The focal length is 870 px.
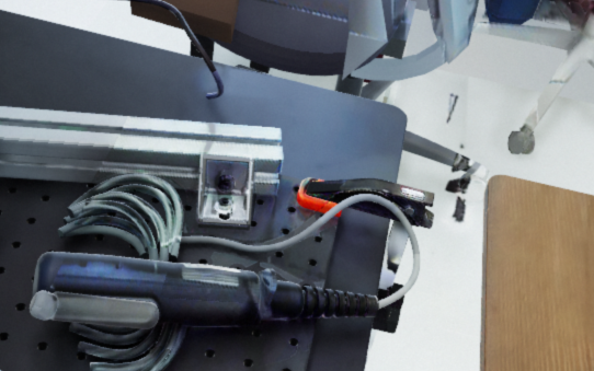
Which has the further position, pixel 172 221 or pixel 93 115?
pixel 93 115

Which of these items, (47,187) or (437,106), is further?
(437,106)

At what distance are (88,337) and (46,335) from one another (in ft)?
0.098

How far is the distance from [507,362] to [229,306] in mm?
223

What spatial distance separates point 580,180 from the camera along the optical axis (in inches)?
78.87

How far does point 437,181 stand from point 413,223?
4.174 ft

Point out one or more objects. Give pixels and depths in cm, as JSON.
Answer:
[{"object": "cable", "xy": [198, 45], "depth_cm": 71.7}]

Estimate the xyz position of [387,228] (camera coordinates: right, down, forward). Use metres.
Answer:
(0.072, 0.034, 0.695)

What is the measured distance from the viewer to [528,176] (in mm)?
1984

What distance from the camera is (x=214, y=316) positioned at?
1.804 feet

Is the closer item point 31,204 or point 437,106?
point 31,204

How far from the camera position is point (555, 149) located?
2082 millimetres

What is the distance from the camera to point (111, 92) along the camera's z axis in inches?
30.45

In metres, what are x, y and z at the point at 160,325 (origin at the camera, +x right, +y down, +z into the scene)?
(-0.086, 0.088, 0.547)

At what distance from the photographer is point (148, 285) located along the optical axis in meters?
0.532

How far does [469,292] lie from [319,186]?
1067 millimetres

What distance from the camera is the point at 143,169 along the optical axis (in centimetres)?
66.5

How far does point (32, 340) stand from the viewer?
1.793 ft
